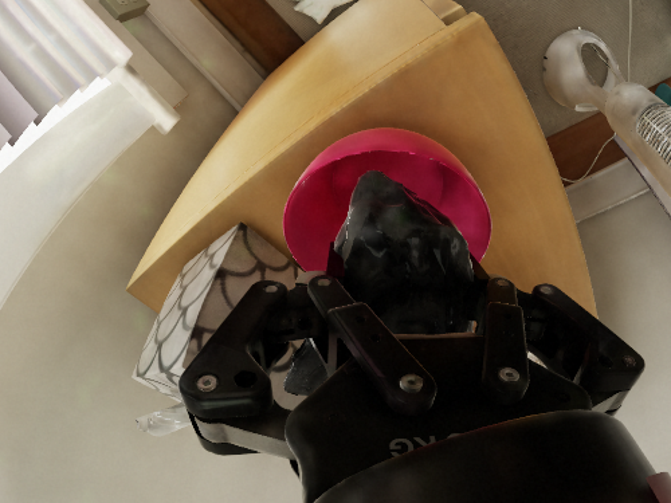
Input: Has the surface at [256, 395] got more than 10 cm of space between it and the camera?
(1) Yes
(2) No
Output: 2
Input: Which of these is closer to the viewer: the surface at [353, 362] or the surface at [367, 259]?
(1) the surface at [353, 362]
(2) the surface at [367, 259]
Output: 1
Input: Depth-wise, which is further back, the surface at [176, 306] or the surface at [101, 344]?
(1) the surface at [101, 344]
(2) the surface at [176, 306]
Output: 1
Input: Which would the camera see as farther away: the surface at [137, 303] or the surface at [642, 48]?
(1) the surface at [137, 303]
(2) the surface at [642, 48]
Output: 2
